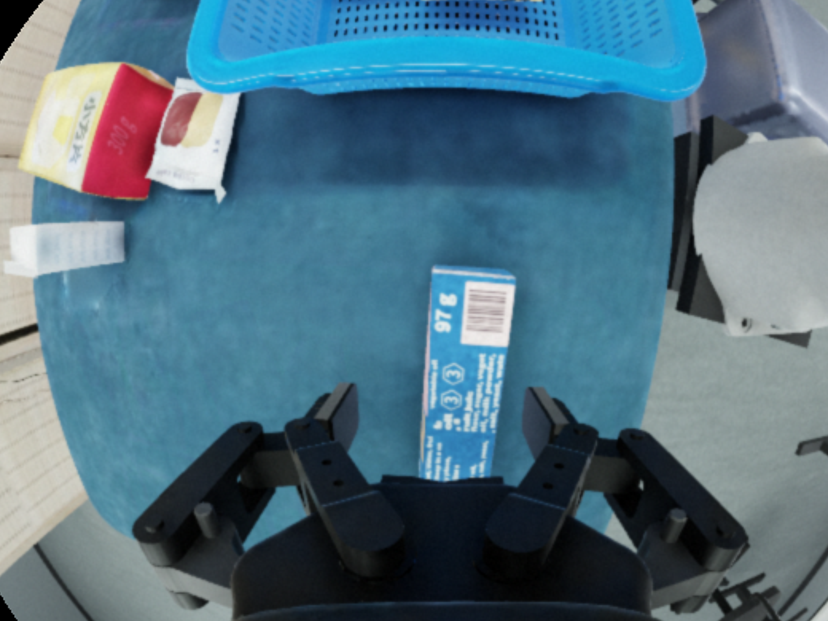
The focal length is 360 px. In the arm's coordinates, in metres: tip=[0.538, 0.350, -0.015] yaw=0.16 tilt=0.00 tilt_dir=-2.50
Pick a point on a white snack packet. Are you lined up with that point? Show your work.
White snack packet: at (203, 158)
Where the gripper would land: (440, 360)
Error right in the image ≈ -0.178 m
Error up in the image ≈ 0.138 m
Image right, in the arm's axes = (cos(yaw), sin(yaw)) = (cos(0.16), sin(0.16)) = (0.987, 0.159)
Image up, in the arm's axes = (-sin(yaw), cos(yaw)) = (-0.159, 0.987)
Move = error right * image right + error up * image up = -0.178 * (0.987, 0.159) + 0.138 * (-0.159, 0.987) = (-0.198, 0.108) m
New position = tip + move = (0.538, 0.350) + (-0.198, 0.108) = (0.340, 0.458) m
Distance to move = sqrt((-0.198)^2 + 0.108^2) = 0.226 m
Lined up (within 0.02 m)? 0.226 >= 0.02, so no
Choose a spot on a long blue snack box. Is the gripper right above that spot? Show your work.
Long blue snack box: at (488, 306)
Where the gripper would land: (440, 360)
Error right in the image ≈ 0.027 m
Error up in the image ≈ 0.033 m
Image right, in the arm's axes = (cos(yaw), sin(yaw)) = (cos(0.16), sin(0.16)) = (0.987, 0.159)
Image up, in the arm's axes = (-sin(yaw), cos(yaw)) = (-0.159, 0.987)
Move = error right * image right + error up * image up = 0.027 * (0.987, 0.159) + 0.033 * (-0.159, 0.987) = (0.021, 0.037) m
New position = tip + move = (0.538, 0.350) + (0.021, 0.037) = (0.559, 0.387) m
Distance to move = sqrt(0.021^2 + 0.037^2) = 0.043 m
Lined up (within 0.02 m)? 0.043 >= 0.02, so no
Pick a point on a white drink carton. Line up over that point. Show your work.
White drink carton: at (99, 247)
Where the gripper would land: (440, 360)
Error right in the image ≈ -0.295 m
Error up in the image ≈ 0.081 m
Image right, in the arm's axes = (cos(yaw), sin(yaw)) = (cos(0.16), sin(0.16)) = (0.987, 0.159)
Image up, in the arm's axes = (-sin(yaw), cos(yaw)) = (-0.159, 0.987)
Move = error right * image right + error up * image up = -0.295 * (0.987, 0.159) + 0.081 * (-0.159, 0.987) = (-0.304, 0.033) m
New position = tip + move = (0.538, 0.350) + (-0.304, 0.033) = (0.234, 0.383) m
Distance to move = sqrt((-0.304)^2 + 0.033^2) = 0.306 m
Already lined up (within 0.02 m)? 0.306 >= 0.02, so no
